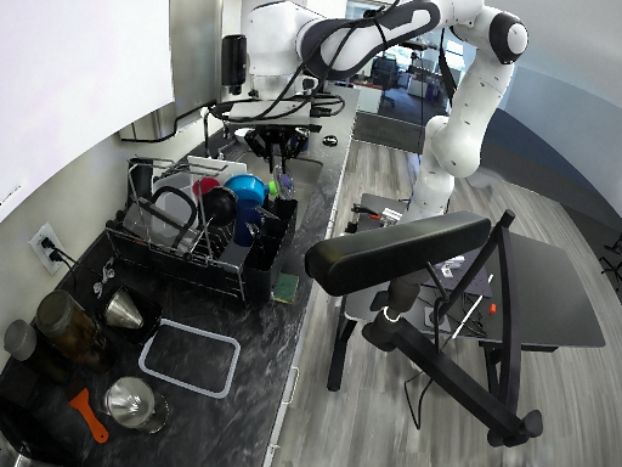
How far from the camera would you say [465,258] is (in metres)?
0.867

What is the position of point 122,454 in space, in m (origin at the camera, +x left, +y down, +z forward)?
(0.378, 0.442, 0.315)

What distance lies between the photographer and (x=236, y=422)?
42.6cm

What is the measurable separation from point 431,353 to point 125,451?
59.1 cm

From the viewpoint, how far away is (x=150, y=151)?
0.759 metres

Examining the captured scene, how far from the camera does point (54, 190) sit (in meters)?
0.423

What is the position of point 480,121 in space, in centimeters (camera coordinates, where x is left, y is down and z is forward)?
(-40.3, -26.7, 51.6)

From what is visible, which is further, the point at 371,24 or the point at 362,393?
the point at 362,393

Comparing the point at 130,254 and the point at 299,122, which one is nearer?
the point at 299,122

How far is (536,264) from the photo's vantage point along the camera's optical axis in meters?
0.899

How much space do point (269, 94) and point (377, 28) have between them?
8.41 inches

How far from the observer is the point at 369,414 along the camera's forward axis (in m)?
1.169

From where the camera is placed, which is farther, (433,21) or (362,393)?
(362,393)

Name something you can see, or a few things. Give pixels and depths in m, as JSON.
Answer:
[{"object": "cutlery caddy", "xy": [280, 235], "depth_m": 0.676}, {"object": "brown canister", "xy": [67, 319], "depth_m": 0.323}]

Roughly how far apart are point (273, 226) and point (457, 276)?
2.012 feet

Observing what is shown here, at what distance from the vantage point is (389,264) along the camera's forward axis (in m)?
0.169

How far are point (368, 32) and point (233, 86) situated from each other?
3.107ft

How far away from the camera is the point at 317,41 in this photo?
309 millimetres
